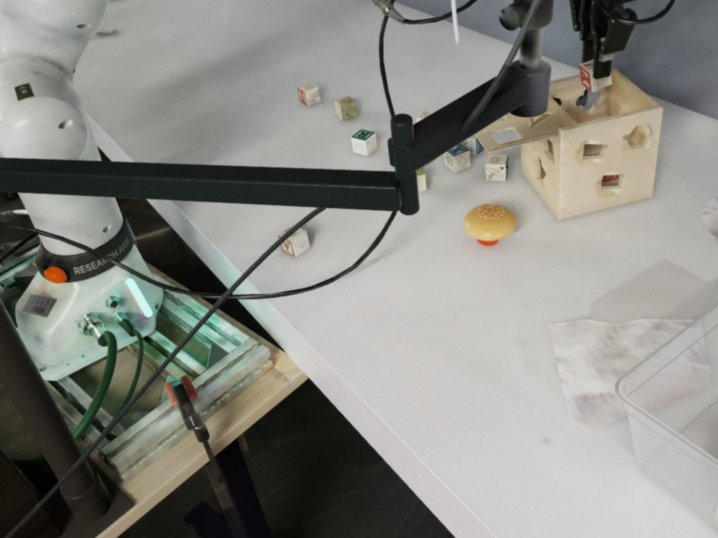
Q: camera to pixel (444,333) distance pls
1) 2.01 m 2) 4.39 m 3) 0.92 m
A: 3
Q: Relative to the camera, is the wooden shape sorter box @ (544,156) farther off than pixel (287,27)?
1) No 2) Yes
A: 1
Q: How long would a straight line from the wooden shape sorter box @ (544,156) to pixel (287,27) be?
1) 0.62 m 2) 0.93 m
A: 2
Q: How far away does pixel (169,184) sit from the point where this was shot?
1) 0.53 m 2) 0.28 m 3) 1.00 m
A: 1
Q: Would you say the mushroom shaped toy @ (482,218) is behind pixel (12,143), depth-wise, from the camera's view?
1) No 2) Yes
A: 2
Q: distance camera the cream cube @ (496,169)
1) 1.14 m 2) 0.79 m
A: 1
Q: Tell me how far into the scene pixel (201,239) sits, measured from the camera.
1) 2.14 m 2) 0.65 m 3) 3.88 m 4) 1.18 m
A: 4
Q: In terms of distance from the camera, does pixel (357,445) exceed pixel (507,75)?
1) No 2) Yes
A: 2
